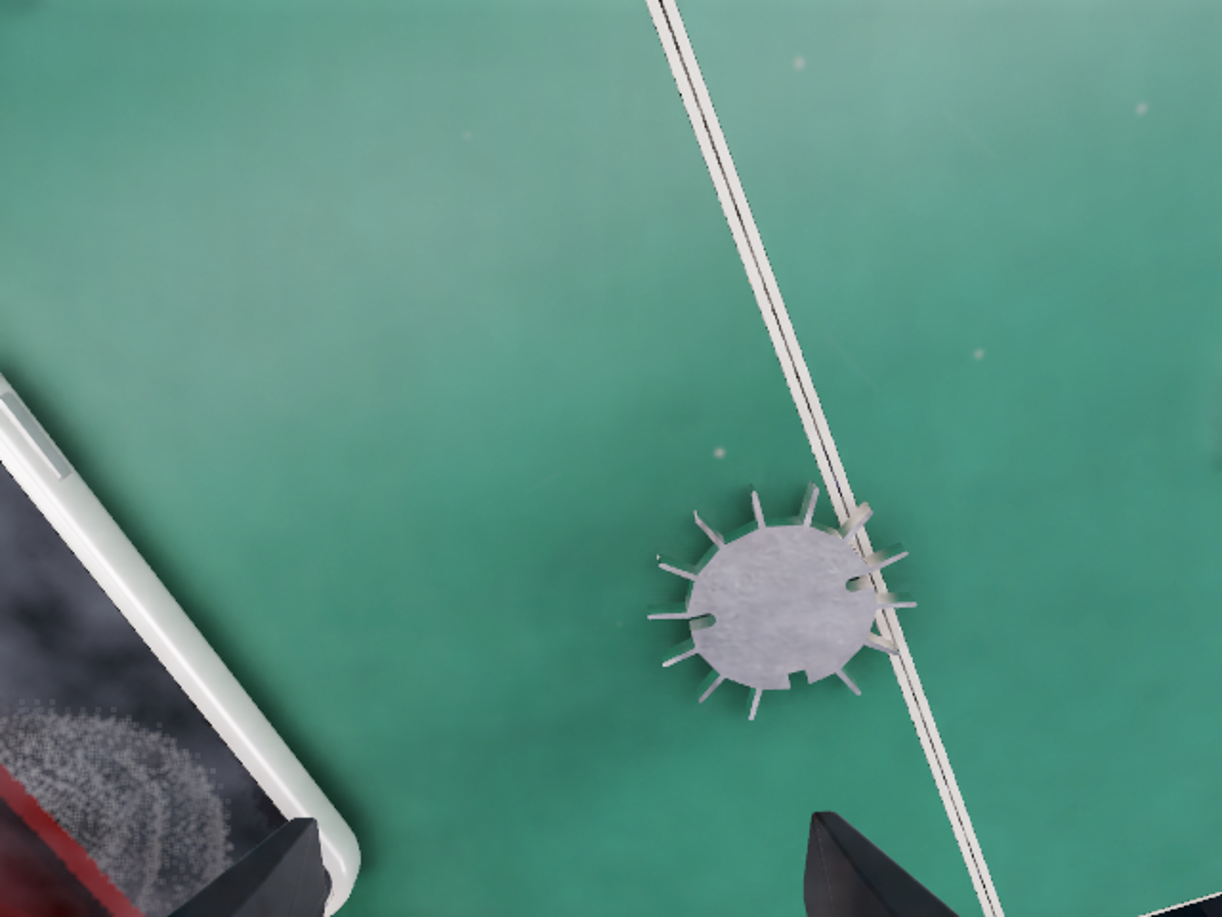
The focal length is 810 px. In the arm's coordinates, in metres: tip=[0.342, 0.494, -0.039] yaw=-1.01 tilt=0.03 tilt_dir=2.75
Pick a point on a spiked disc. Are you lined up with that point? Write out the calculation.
Spiked disc: pixel (808, 604)
Where the gripper would land: (578, 639)
Error right in the image ≈ 0.041 m
Error up in the image ≈ 0.010 m
Image right, in the arm's axes = (cos(yaw), sin(yaw)) = (cos(-1.01), sin(-1.01)) = (0.532, -0.847)
Image up, in the arm's axes = (-sin(yaw), cos(yaw)) = (0.847, 0.532)
Move = error right * image right + error up * image up = 0.041 * (0.532, -0.847) + 0.010 * (0.847, 0.532) = (0.030, -0.029) m
Goal = tip + move = (0.342, 0.494) + (0.030, -0.029) = (0.372, 0.465) m
Distance to move = sqrt(0.030^2 + (-0.029)^2) = 0.042 m
Lined up (within 0.02 m)? 0.042 >= 0.02, so no
